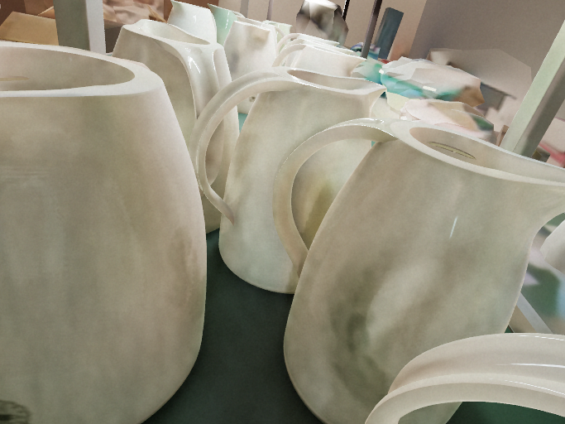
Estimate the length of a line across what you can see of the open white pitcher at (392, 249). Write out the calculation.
Real size ≈ 21.6 cm
Opposite edges: (290, 379), (479, 139)
Size in the image = √((479 - 290)² + (379 - 139)²) = 305 px
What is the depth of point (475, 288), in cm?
16.9
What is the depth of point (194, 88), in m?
0.271
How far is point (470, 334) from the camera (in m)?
0.179
